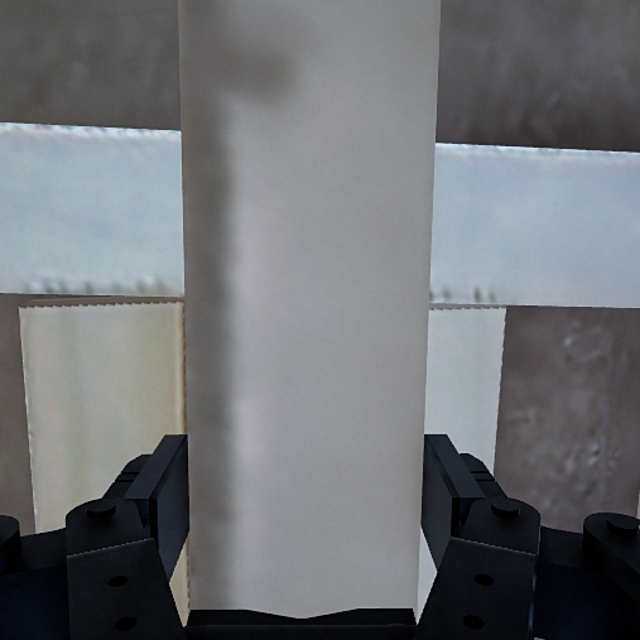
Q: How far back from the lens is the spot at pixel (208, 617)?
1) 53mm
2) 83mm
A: 2
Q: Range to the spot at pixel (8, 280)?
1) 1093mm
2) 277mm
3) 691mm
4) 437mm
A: 2
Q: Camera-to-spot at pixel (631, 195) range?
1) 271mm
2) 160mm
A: 1
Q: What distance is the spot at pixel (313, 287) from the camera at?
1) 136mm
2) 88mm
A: 1
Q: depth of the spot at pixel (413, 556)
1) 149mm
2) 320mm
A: 1
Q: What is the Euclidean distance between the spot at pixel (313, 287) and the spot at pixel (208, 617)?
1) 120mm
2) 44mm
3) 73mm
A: 3
